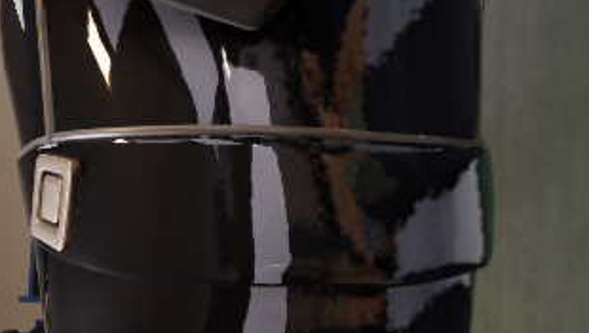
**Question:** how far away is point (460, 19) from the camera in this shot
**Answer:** 71 mm

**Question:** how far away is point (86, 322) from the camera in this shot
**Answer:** 52 mm

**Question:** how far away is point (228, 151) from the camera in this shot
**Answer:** 51 mm

